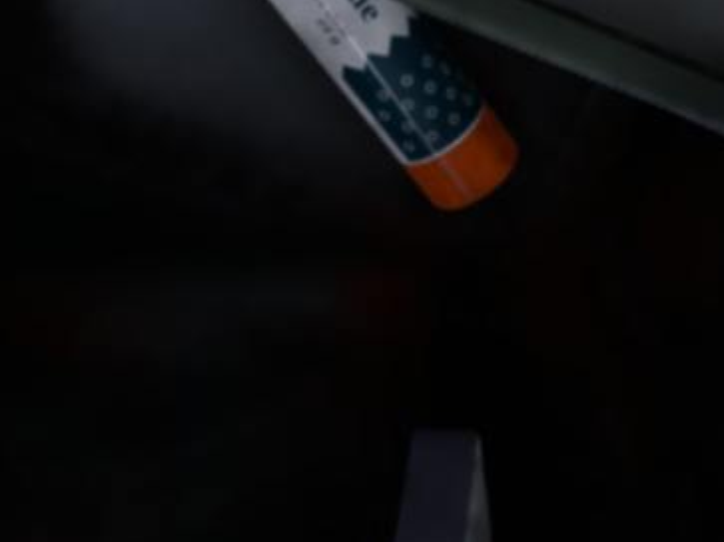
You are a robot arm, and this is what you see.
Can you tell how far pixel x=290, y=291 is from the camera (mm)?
Approximately 287mm.
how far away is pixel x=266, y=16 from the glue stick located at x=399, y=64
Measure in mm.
Straight line: 40mm.
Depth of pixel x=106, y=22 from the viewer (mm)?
Looks like 298mm.
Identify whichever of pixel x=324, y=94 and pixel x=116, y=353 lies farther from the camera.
Pixel x=324, y=94 sits farther back.
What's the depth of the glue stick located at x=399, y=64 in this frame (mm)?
Roughly 280mm from the viewpoint.
